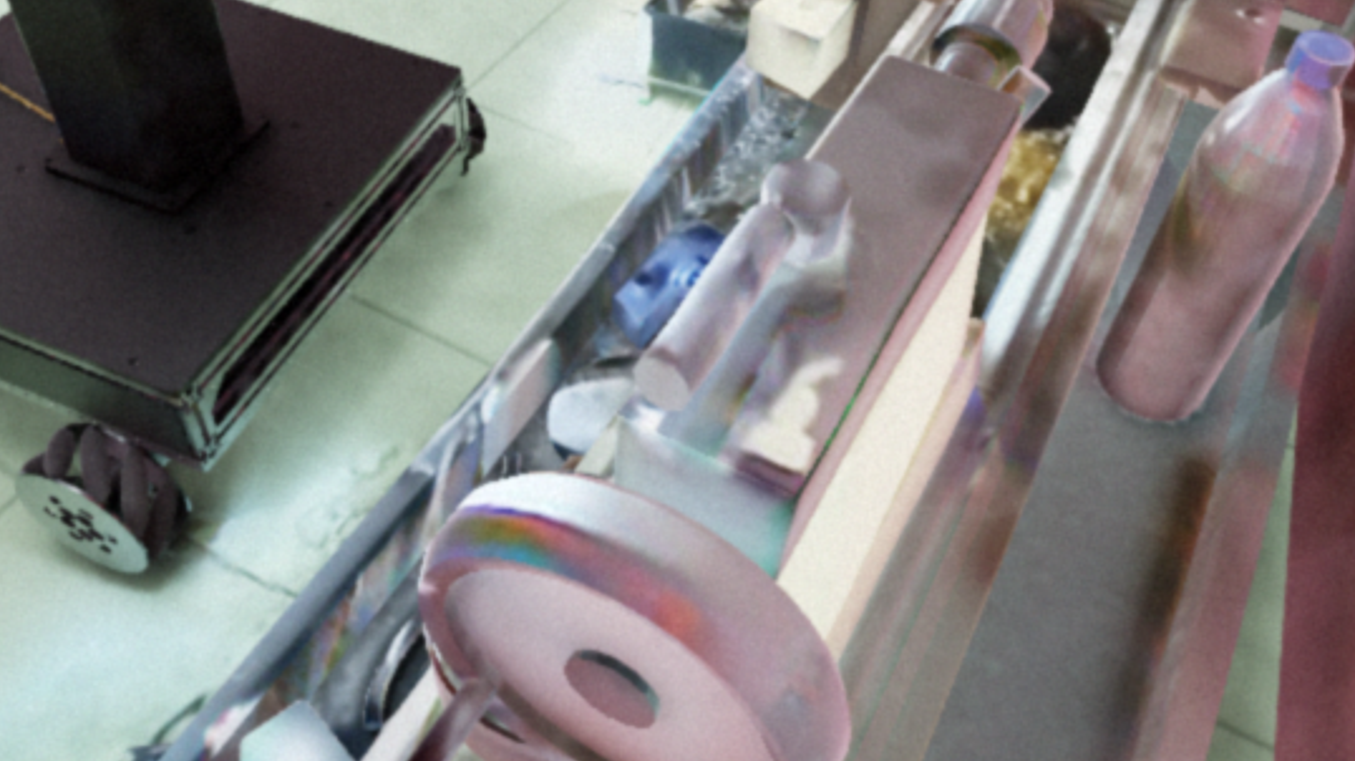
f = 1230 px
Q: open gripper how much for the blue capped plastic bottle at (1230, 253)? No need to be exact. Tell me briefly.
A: The blue capped plastic bottle at (1230, 253): about 8 cm.
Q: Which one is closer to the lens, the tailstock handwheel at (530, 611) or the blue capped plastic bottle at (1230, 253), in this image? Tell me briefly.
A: The tailstock handwheel, I think.
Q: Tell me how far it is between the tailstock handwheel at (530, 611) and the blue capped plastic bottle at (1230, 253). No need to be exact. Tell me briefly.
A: I get 55 cm.
